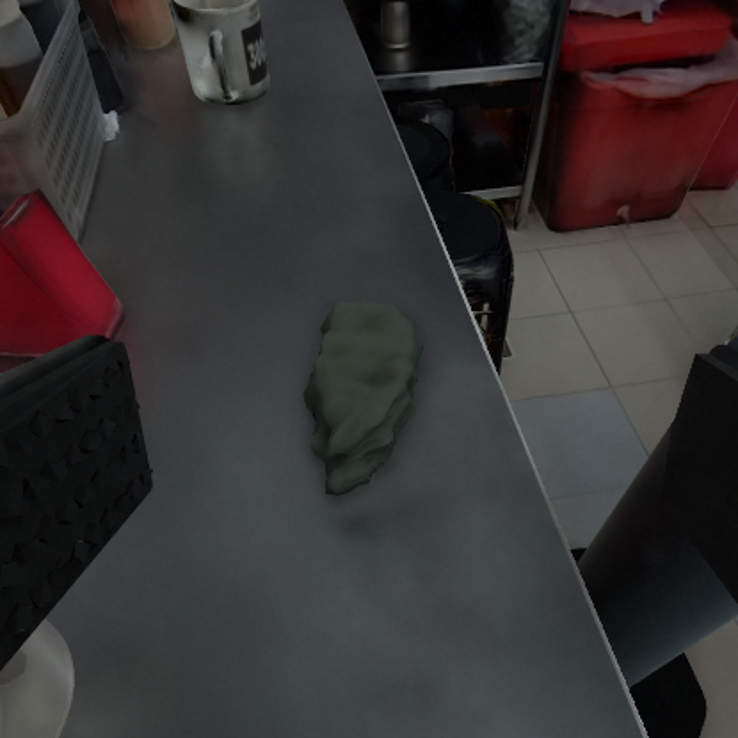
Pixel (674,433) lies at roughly 8.6 centimetres from the camera.
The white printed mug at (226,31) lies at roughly 64.9 centimetres from the camera.
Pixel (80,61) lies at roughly 60.4 centimetres from the camera.
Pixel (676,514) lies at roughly 8.2 centimetres from the camera.
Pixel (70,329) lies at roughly 42.5 centimetres from the camera.
